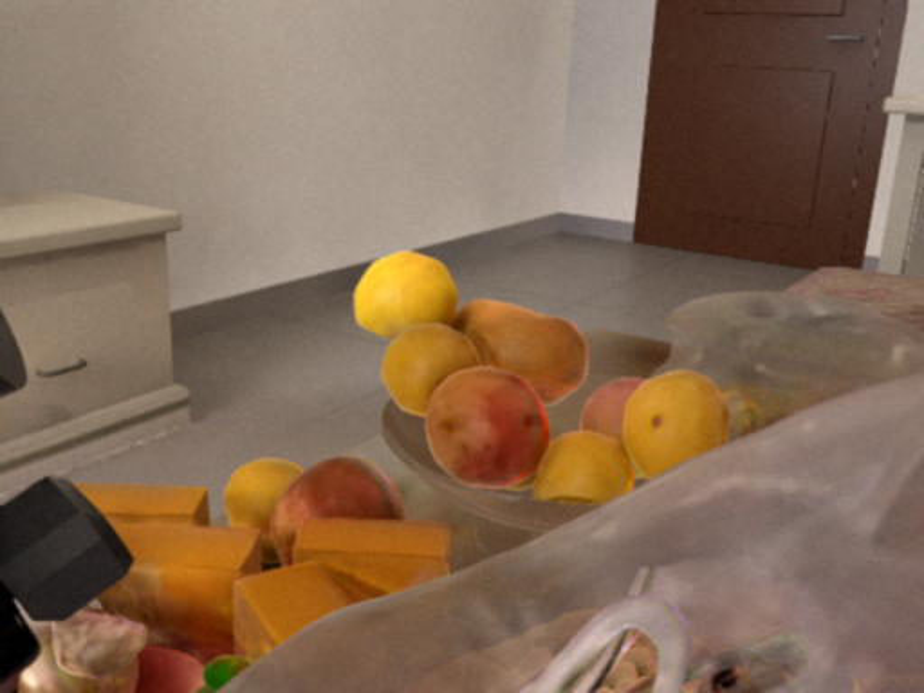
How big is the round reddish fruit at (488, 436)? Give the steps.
True span: about 8.6 cm
Edge pixels: (488, 366), (488, 489)
Span in the image = 489 - 366 = 123 px
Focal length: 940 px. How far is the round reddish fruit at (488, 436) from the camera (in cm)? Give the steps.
Distance = focal length * true span / span in the image = 940 * 8.6 / 123 = 65.7 cm
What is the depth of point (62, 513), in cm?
34.3
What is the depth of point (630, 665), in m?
0.416
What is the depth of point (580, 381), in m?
0.792
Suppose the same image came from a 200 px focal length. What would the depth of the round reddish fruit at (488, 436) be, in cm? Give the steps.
Distance = focal length * true span / span in the image = 200 * 8.6 / 123 = 14.0 cm
